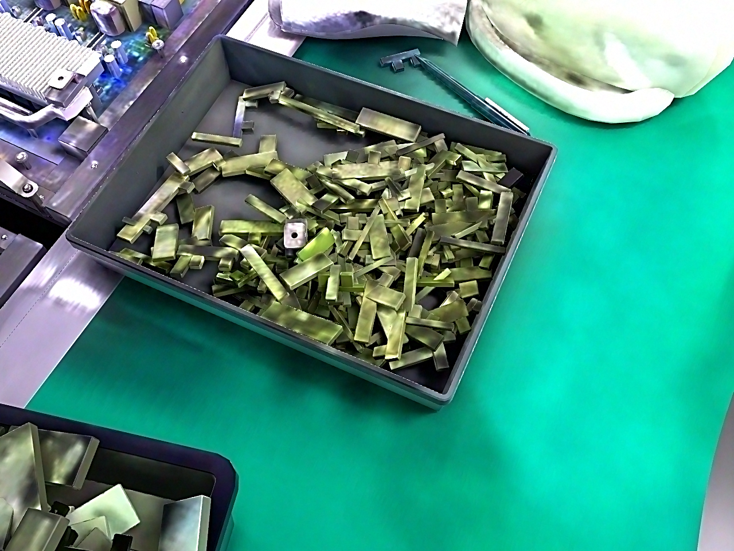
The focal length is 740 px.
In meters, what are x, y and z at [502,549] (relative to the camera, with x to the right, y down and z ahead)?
(0.069, 0.139, 0.375)

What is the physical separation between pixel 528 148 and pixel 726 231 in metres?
0.132

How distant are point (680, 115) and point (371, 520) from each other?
33.6 centimetres

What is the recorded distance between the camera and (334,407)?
1.355 feet

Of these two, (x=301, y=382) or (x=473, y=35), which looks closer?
(x=301, y=382)

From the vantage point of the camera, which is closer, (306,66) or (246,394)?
(246,394)

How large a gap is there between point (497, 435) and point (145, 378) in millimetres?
201

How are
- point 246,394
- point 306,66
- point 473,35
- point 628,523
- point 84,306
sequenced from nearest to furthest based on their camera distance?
point 628,523 → point 246,394 → point 84,306 → point 306,66 → point 473,35

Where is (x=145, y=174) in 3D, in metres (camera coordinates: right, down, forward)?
(-0.142, -0.064, 0.473)

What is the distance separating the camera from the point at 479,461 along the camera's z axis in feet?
1.299

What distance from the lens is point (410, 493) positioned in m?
0.389

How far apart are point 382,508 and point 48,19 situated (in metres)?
0.442

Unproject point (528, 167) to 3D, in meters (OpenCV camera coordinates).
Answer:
(0.102, -0.068, 0.466)

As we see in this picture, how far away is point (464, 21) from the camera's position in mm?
549

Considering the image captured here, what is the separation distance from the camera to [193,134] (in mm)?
485

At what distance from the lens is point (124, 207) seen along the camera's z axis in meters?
0.464

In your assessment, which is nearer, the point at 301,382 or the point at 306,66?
the point at 301,382

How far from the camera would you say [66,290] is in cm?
45.4

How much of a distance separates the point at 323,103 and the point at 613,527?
1.037ft

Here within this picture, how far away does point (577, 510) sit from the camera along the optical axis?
382 millimetres

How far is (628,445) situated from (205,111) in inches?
13.52

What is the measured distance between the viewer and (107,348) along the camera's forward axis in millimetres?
435

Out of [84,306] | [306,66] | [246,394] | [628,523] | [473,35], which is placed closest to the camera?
[628,523]
